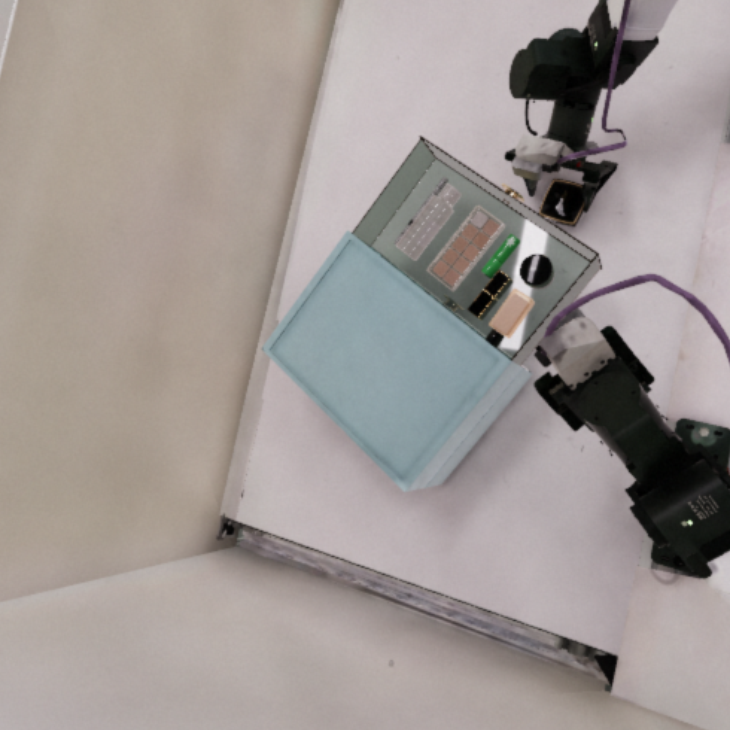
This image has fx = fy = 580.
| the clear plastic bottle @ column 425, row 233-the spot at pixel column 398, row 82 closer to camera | the clear plastic bottle @ column 425, row 233 |
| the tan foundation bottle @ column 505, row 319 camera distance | 0.821 metres |
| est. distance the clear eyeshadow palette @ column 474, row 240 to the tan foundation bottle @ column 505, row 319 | 0.135 metres |
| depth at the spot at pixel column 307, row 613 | 0.912 metres |
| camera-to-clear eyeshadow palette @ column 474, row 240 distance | 0.867 metres |
